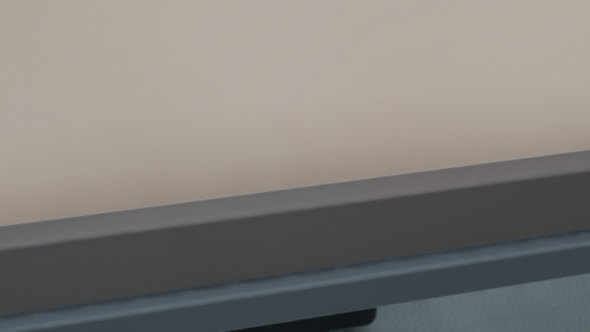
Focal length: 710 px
**Question:** Point (6, 95) is how far from the camera, in centimetres?
**Answer:** around 34.3 cm

**Question:** Point (311, 301) is how far from the camera, in centimetres?
**Answer:** around 42.2 cm

**Question:** Point (123, 132) is how far from the camera, in centimetres?
**Answer:** around 37.0 cm

**Question:** Point (309, 22) is how far from the camera, in centimetres?
**Answer:** around 35.4 cm

